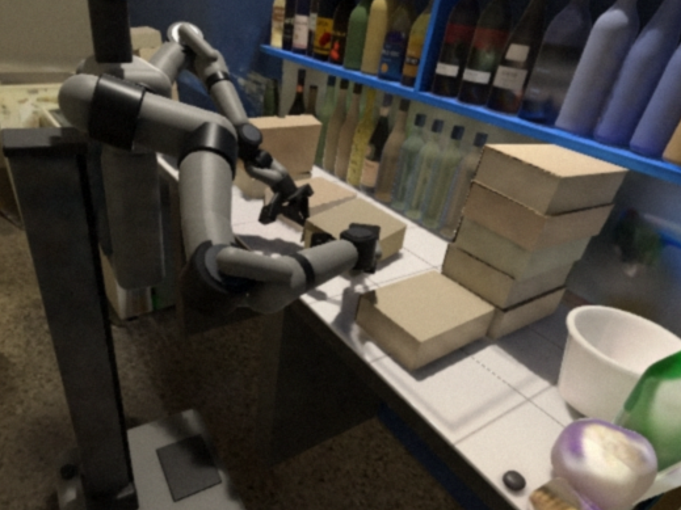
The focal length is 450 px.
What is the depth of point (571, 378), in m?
0.76
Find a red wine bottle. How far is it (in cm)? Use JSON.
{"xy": [515, 87], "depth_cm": 102.1}
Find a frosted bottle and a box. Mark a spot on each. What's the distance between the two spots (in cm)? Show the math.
Frosted bottle: pixel (617, 26), depth ≈ 82.4 cm
Box: pixel (483, 281), depth ≈ 89.8 cm
Difference in the image plane ≈ 51.2 cm
Depth difference = 89.8 - 82.4 = 7.4 cm
Distance = √(difference in the image plane² + depth difference²) = √(51.2² + 7.4²) = 51.7 cm
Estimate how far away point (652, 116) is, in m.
0.81
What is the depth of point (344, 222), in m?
1.11
